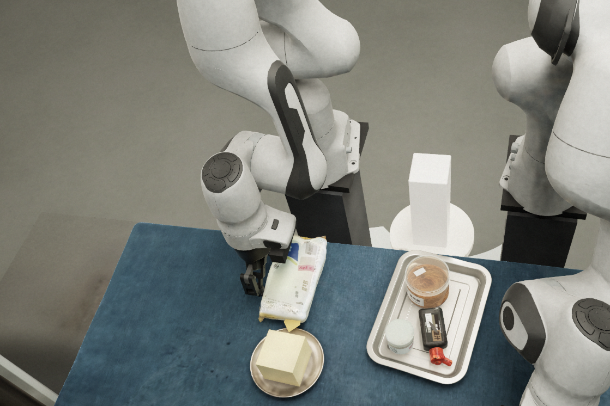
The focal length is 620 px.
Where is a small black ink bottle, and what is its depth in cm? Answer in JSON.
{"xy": [434, 335], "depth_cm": 112.6}
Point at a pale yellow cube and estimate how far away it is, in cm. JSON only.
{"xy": [273, 357], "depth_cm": 109.9}
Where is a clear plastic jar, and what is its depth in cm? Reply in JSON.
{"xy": [417, 299], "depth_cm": 117.1}
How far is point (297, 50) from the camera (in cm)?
110.6
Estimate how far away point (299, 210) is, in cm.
148.0
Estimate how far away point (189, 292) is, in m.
1.285
